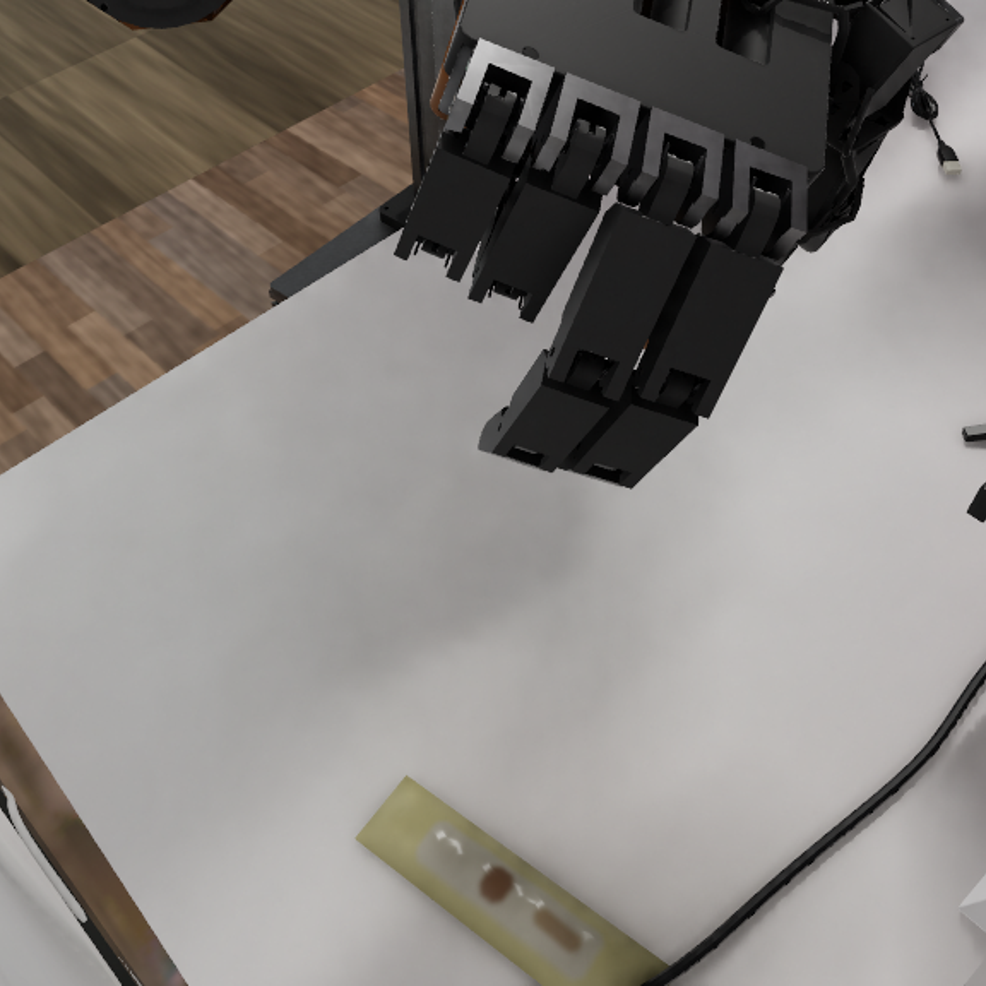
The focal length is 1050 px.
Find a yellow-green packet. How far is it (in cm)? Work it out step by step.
Location: (507, 896)
Edges: (484, 939), (535, 869)
Size in pixels = sqrt((535 - 484)^2 + (939 - 869)^2) = 87 px
Physical size ≈ 4.1 cm
Depth = focal length * physical size / size in pixels = 1050 * 4.1 / 87 = 49.5 cm
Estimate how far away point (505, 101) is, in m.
0.314
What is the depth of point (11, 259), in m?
2.105
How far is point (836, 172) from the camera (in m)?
0.403
